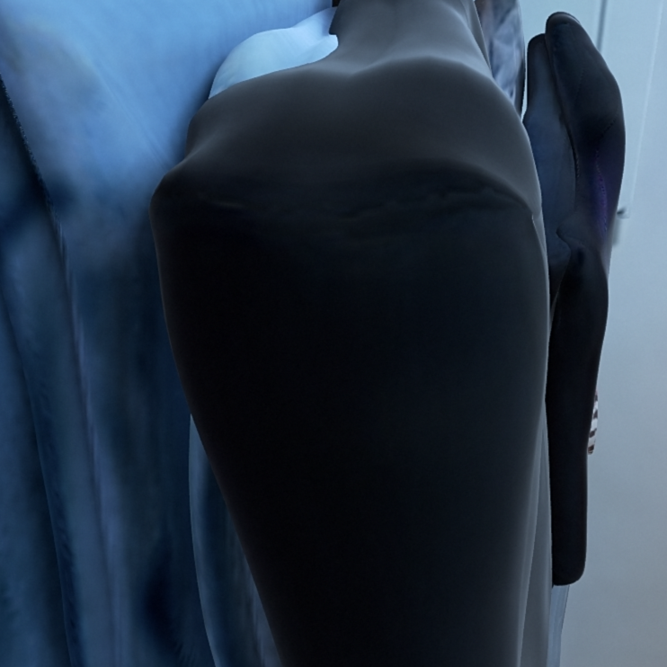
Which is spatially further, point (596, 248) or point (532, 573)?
point (596, 248)

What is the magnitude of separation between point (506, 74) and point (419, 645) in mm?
476

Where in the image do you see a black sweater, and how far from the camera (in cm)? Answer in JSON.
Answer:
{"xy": [395, 593], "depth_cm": 12.5}

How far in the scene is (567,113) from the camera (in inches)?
20.93

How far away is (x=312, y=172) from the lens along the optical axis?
0.339ft

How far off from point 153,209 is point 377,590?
0.053m

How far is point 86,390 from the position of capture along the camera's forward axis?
0.159 m

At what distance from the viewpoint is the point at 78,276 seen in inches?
5.79

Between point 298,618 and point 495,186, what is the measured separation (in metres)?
0.060

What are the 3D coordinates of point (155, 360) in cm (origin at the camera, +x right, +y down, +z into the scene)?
(-2.8, 0.4, 16.1)

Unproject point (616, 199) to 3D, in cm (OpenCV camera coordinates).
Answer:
(13.7, -6.5, 49.0)

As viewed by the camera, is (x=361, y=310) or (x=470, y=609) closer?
(x=361, y=310)

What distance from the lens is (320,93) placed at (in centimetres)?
12.8

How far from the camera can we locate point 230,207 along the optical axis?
0.099 metres

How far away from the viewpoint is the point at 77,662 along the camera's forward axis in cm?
18.5

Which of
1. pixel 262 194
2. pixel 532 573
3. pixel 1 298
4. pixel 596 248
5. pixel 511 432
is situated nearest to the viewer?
pixel 262 194

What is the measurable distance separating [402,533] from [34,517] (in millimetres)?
75

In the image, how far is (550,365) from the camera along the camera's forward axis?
0.503m
